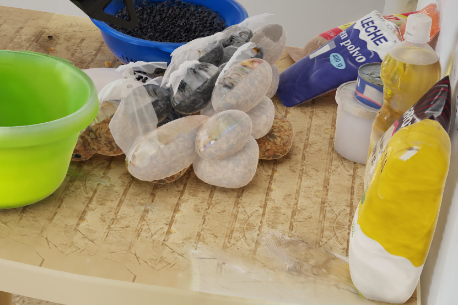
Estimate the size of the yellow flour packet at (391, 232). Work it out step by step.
True size: about 21.4 cm
Edge pixels: (374, 299), (421, 120)
Size in the image = sqrt((421 - 374)^2 + (299 - 120)^2) = 185 px
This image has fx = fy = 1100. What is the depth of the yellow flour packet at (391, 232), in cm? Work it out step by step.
Depth = focal length * true size / size in the image = 1100 * 21.4 / 185 = 127.2 cm
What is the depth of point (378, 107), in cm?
154.0
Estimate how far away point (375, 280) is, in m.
1.27
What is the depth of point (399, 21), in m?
1.87
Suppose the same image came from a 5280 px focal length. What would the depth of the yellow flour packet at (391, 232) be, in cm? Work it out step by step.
Depth = focal length * true size / size in the image = 5280 * 21.4 / 185 = 610.8 cm
